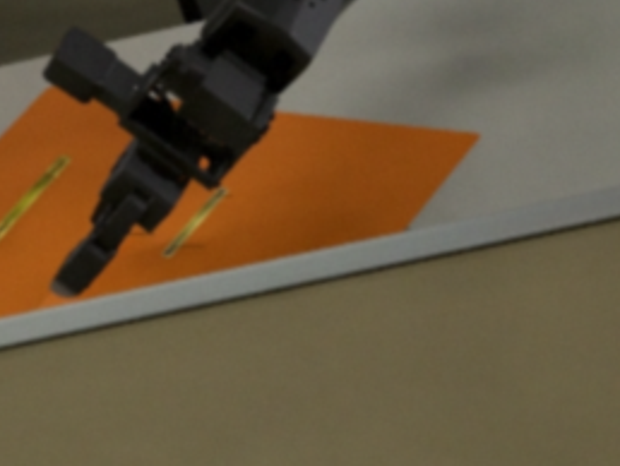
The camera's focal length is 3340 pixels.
the spot at (373,159) camera distance (m) = 2.99
camera range to the spot at (171,277) (m) = 2.92
the spot at (155,248) depth (m) = 2.97
the spot at (217,116) range from camera (m) = 2.70
